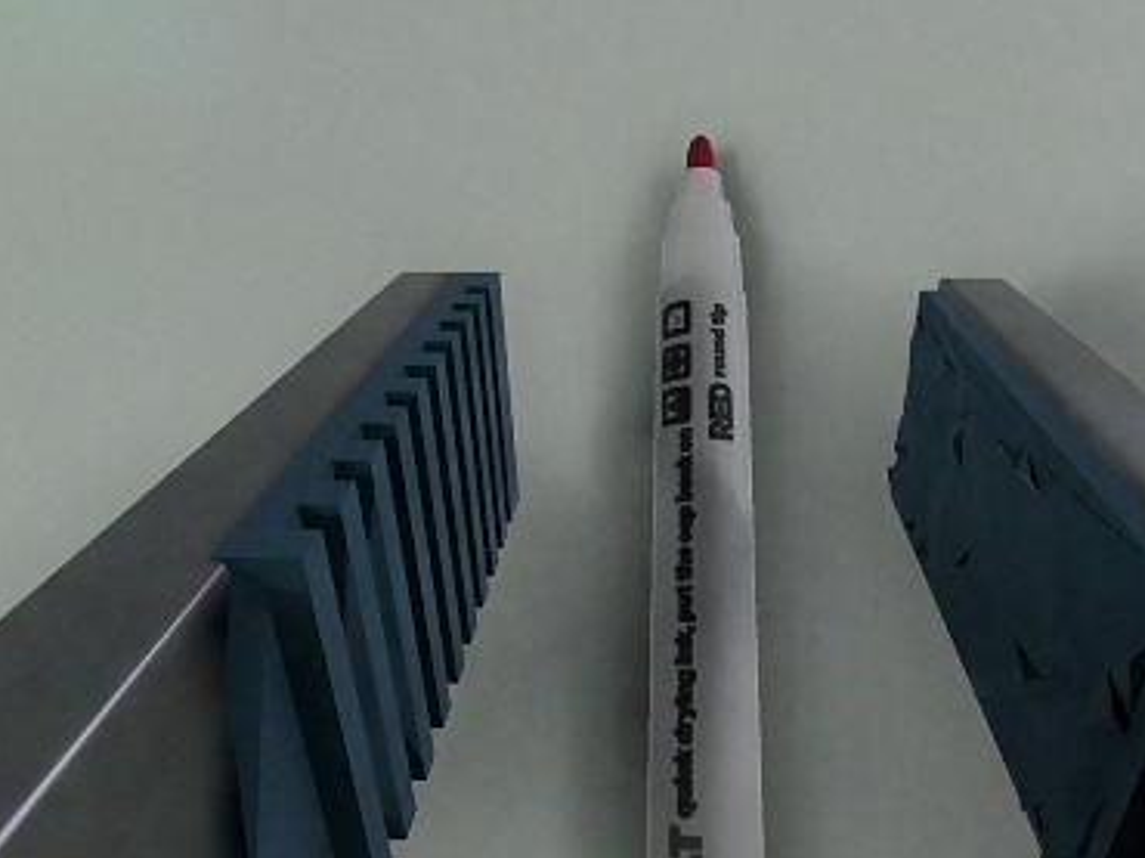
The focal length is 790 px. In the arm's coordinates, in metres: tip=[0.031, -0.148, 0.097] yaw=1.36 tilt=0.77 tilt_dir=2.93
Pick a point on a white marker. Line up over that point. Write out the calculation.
White marker: pixel (713, 531)
Going straight down, the gripper lands at: (695, 450)
Offset right in the picture ~ 0.002 m
Offset up in the picture ~ -0.010 m
Picture right, in the arm's axes = (cos(yaw), sin(yaw)) = (cos(1.36), sin(1.36)) = (0.209, 0.978)
Picture up, in the arm's axes = (-sin(yaw), cos(yaw)) = (-0.978, 0.209)
Move = offset right * picture right + offset up * picture up = 0.002 * (0.209, 0.978) + (-0.010) * (-0.978, 0.209) = (0.010, 0.000) m
New position = tip + move = (0.031, -0.148) + (0.010, 0.000) = (0.041, -0.148) m
Length of the move = sqrt(0.010**2 + 0.000**2) = 0.010 m
Lined up to begin with (within 0.02 m)? 0.010 < 0.02, so yes
